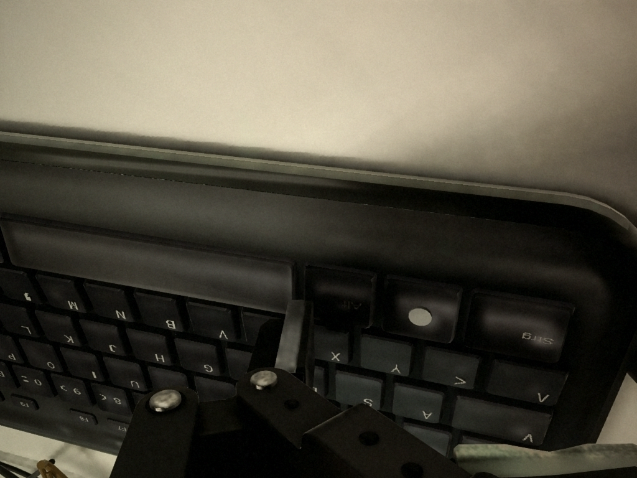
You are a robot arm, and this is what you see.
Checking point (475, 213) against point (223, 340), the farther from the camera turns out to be point (223, 340).
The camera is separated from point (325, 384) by 18 cm.
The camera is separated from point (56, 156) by 16 cm.
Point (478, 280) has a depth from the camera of 14 cm.
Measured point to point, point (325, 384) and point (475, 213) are 8 cm apart.
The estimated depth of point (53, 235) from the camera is 18 cm.
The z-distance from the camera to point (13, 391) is 25 cm.
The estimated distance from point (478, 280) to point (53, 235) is 13 cm.
